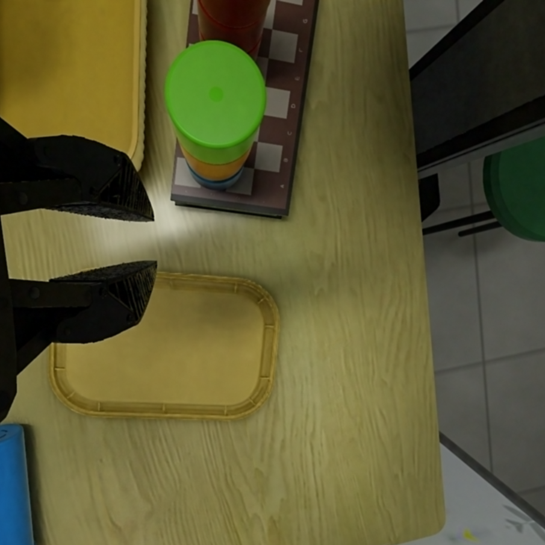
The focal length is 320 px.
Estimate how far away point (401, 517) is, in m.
0.43
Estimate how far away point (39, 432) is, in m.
0.37
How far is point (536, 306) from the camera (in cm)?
123.7
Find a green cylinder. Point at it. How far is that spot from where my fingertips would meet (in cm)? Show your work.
Where the fingertips would meet: pixel (148, 241), depth ~ 20.0 cm
Green cylinder: pixel (218, 80), depth ~ 17.0 cm
Ahead = object depth - fingertip depth = 17.0 - 20.0 = -3.0 cm
Right of the fingertips ~ 4.6 cm
Down from the fingertips ~ -8.0 cm
Distance = sqrt(ahead**2 + right**2 + down**2) = sqrt((-3.0)**2 + 4.6**2 + (-8.0)**2) = 9.7 cm
